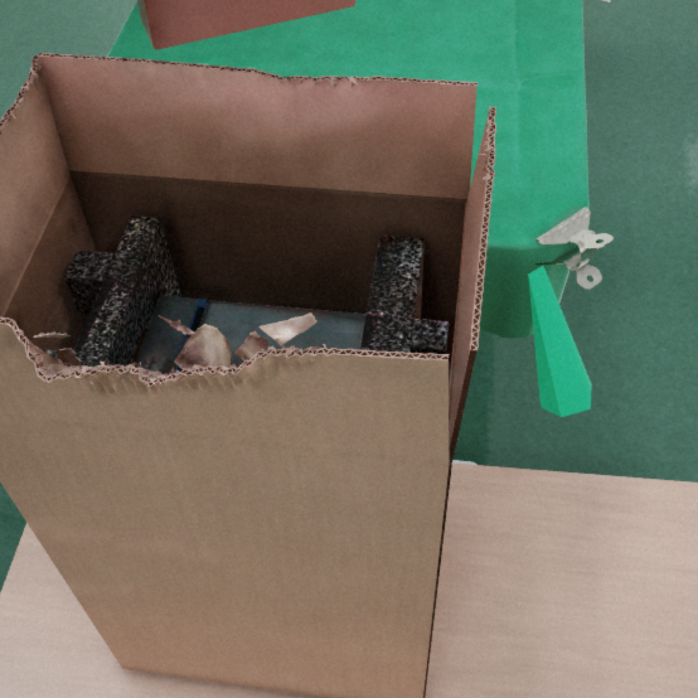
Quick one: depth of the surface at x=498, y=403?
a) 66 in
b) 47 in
a)
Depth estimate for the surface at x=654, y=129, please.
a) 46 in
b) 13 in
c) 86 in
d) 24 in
c)
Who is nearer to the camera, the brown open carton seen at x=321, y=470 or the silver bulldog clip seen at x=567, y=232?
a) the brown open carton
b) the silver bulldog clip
a)
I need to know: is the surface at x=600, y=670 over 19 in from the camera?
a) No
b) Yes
b)
